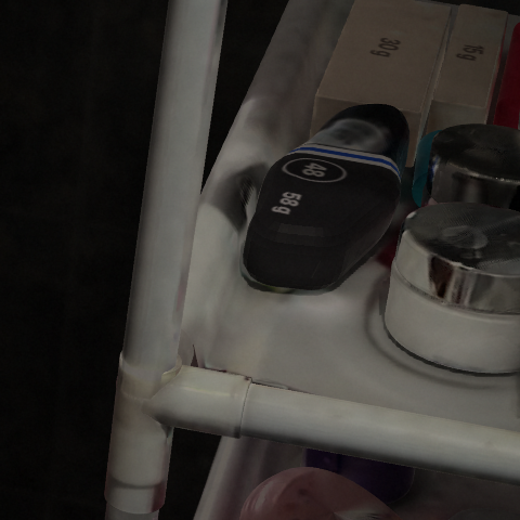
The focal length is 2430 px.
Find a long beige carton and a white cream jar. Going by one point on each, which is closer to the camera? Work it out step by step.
Long beige carton: at (467, 101), depth ≈ 94.1 cm
White cream jar: at (515, 346), depth ≈ 78.1 cm
Compare the depths: 78.1 < 94.1
Closer to the camera: white cream jar
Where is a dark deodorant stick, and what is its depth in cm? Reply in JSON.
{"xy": [347, 169], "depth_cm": 85.0}
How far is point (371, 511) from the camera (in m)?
1.05
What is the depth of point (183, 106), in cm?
67.5
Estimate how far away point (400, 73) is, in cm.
95.7
